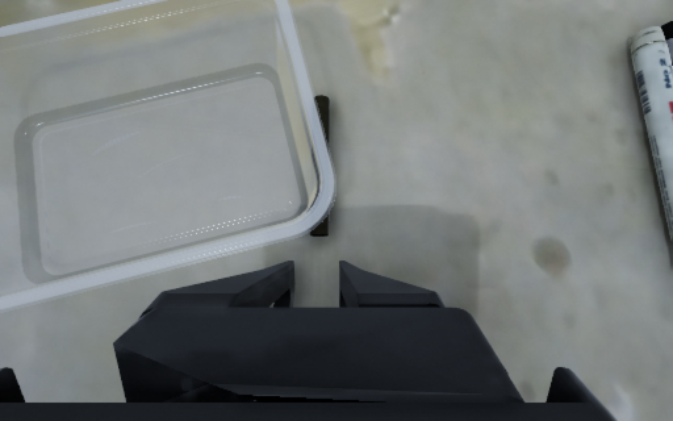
> Does the ray from the fingers go within 3 cm of the surface at (423,162)? Yes or no?
no
> Distance between end-effector fingertips and the white cylinder at pixel (644,36)?
The white cylinder at pixel (644,36) is 21.5 cm away.
> Tell the distance of the fingers tips to the surface at (533,58).
It measures 17.3 cm.
